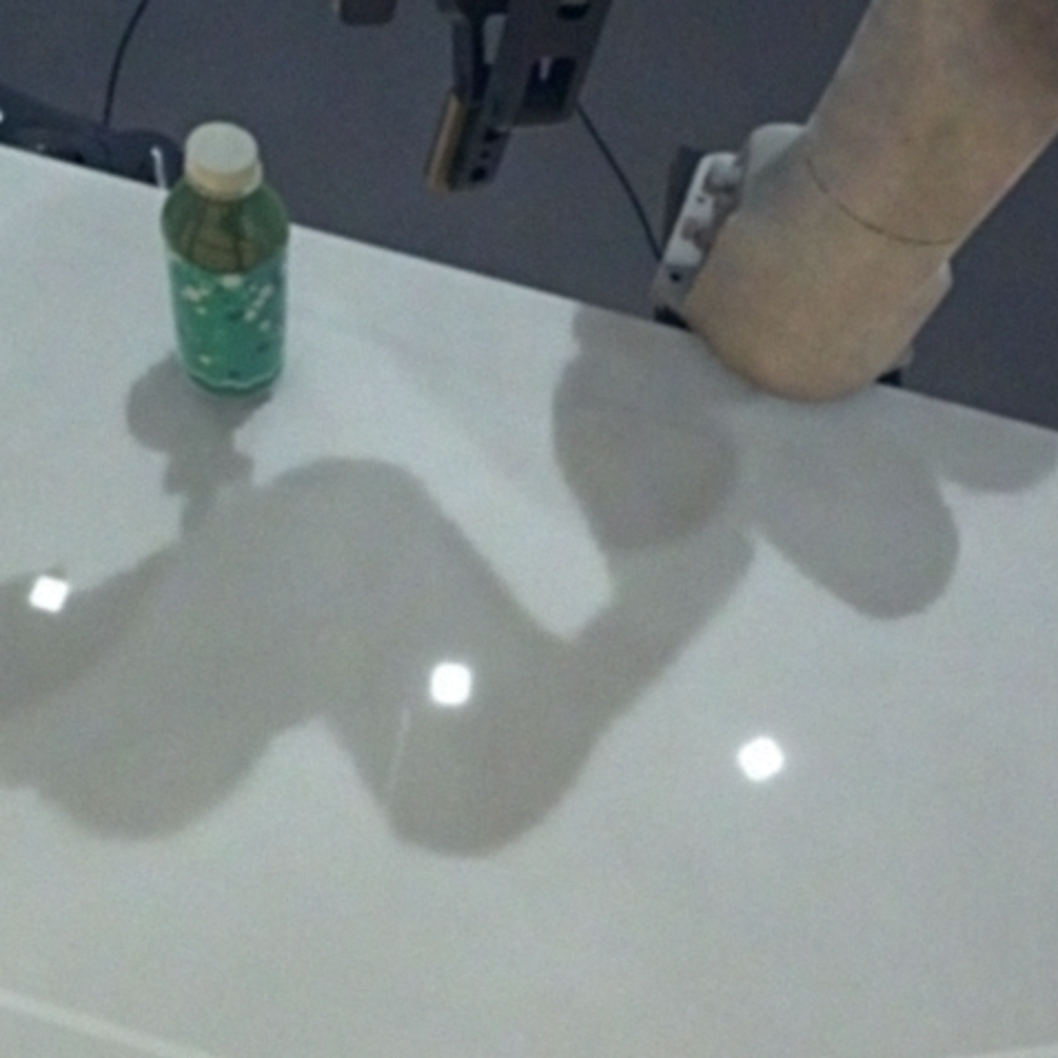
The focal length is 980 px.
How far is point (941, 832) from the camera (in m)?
0.521
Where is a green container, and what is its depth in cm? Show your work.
Position in the image: (225, 282)
Edge pixels: (169, 288), (288, 288)
Size in pixels = 288 − 169 = 119 px
Physical size ≈ 5.6 cm
Distance = focal length × physical size ÷ size in pixels = 980 × 5.6 ÷ 119 = 46.1 cm
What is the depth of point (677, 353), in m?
0.630
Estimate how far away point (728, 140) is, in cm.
203.6
